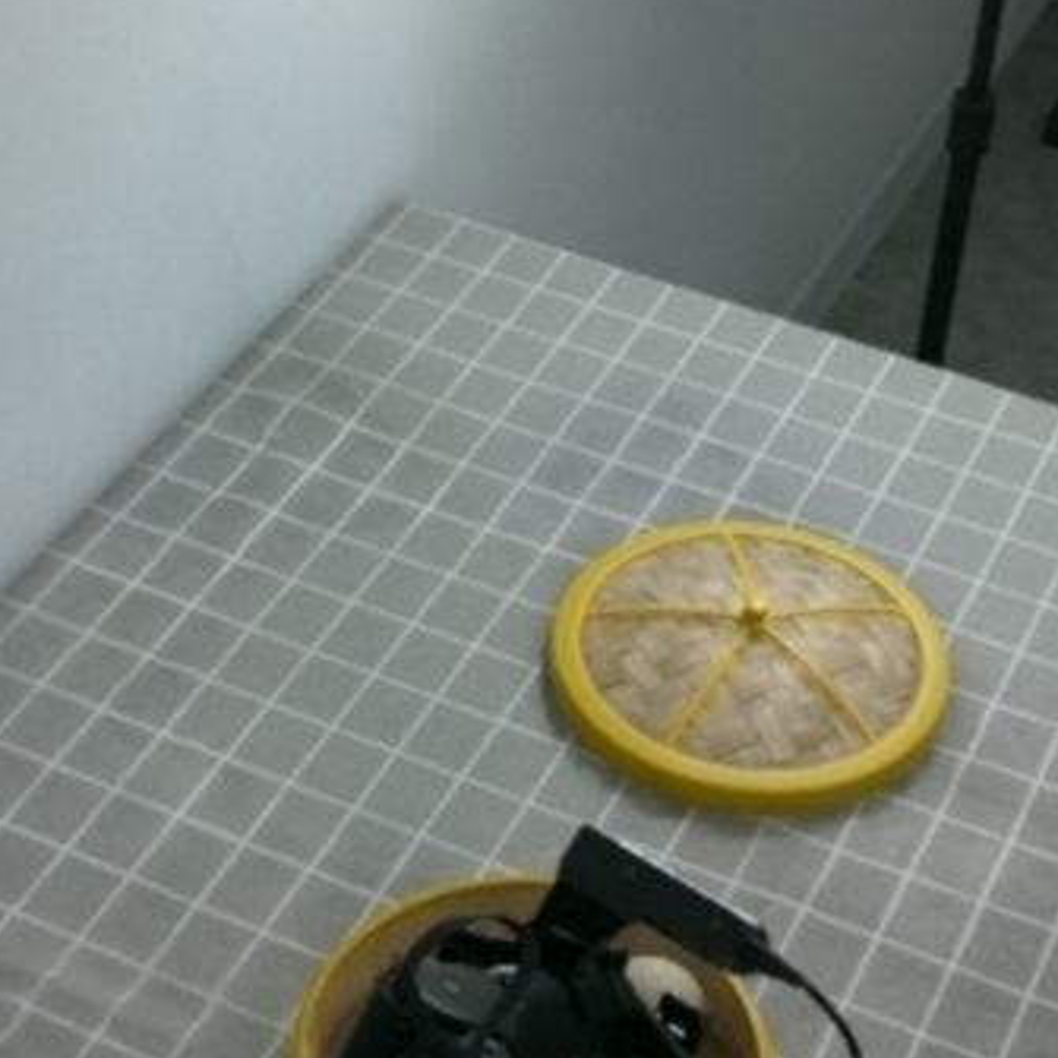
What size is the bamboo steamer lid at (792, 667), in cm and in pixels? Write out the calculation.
Physical span ≈ 21.7 cm
Opposite edges: (553, 667), (946, 667)
Span in the image = 946 − 553 = 393 px
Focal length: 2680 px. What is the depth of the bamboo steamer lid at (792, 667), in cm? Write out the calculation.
Distance from the camera = focal length × physical span ÷ span in the image = 2680 × 21.7 ÷ 393 = 148.0 cm
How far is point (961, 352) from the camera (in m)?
3.01
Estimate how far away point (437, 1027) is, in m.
1.03
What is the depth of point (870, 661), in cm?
146.4
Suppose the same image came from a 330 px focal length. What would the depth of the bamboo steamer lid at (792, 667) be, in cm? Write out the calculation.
Distance from the camera = focal length × physical span ÷ span in the image = 330 × 21.7 ÷ 393 = 18.2 cm
